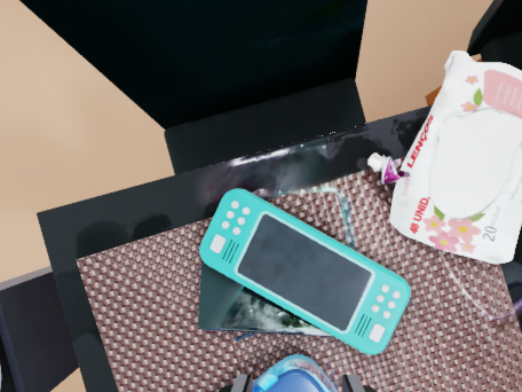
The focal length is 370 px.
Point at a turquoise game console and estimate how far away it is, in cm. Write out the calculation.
Position in the image: (371, 303)
Edge pixels: (211, 219), (397, 323)
Apparent size = √((397 − 211)² + (323 − 219)²) = 213 px
True size ≈ 22.0 cm
Distance = focal length × true size / apparent size = 370 × 22.0 / 213 = 38.2 cm
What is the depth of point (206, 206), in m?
0.41
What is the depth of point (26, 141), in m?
1.22
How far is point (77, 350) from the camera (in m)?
0.42
